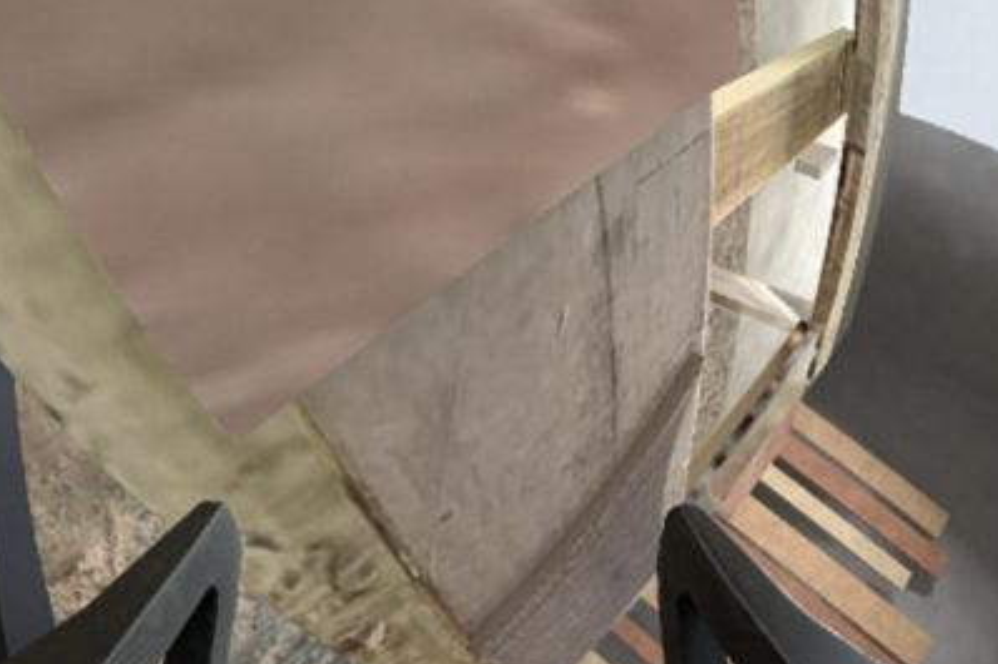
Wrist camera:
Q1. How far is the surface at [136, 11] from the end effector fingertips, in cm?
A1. 9.9 centimetres

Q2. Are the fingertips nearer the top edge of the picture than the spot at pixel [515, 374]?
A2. no

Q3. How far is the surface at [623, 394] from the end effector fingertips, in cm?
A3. 17.4 centimetres

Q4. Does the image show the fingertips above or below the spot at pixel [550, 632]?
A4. above

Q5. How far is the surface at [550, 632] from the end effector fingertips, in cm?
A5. 27.6 centimetres

